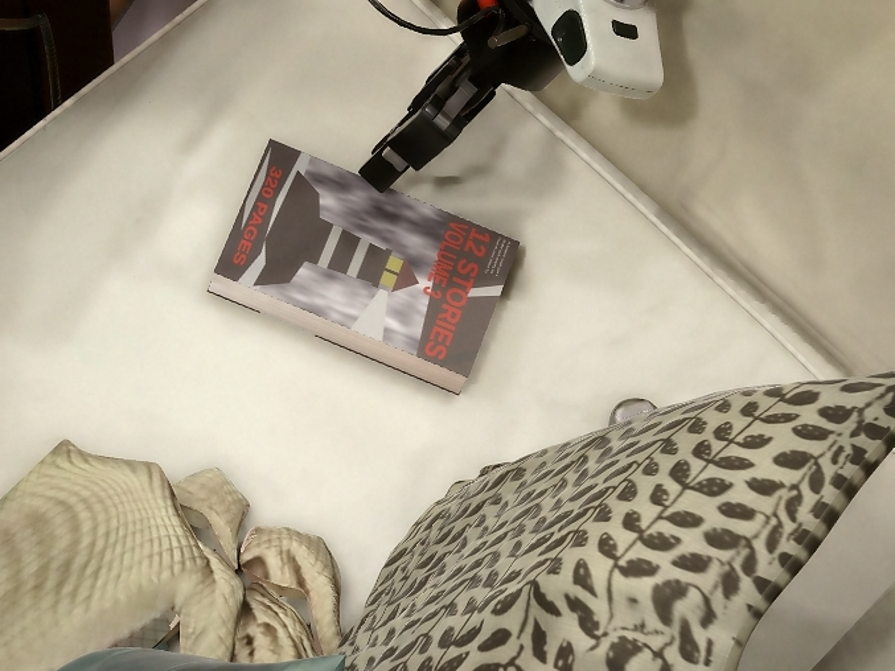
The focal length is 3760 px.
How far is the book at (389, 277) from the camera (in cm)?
234.7
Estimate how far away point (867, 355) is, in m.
2.368
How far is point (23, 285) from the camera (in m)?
2.361
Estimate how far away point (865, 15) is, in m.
2.293
